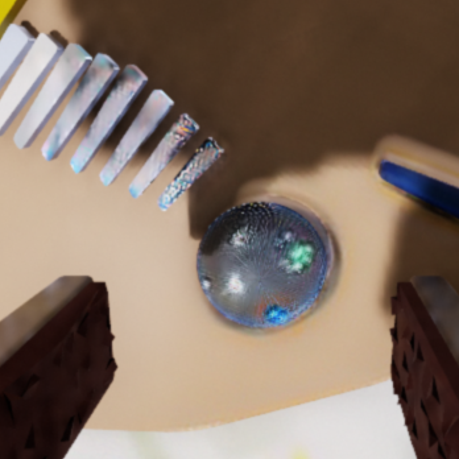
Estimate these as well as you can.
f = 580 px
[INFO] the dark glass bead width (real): 3 cm
